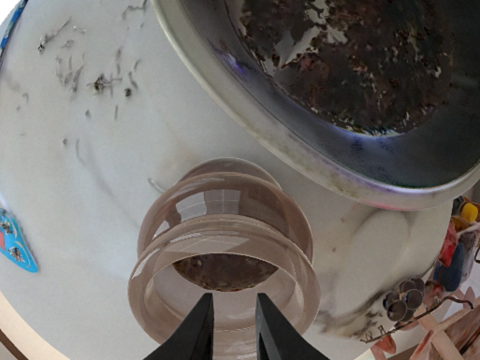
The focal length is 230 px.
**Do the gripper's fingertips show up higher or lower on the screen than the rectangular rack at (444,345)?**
higher

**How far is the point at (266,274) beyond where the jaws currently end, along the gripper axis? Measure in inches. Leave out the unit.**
1.6

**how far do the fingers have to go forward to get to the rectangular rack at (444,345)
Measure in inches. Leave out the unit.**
1.2

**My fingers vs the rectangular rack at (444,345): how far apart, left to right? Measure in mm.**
right by 317

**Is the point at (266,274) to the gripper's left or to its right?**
right

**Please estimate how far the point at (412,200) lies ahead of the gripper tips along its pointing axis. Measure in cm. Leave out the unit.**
2.9

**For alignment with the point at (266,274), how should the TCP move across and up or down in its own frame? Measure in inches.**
right by 0.7, then down by 0.7

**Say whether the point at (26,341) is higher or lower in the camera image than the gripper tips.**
lower

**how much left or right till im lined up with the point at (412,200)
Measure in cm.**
right by 9.7

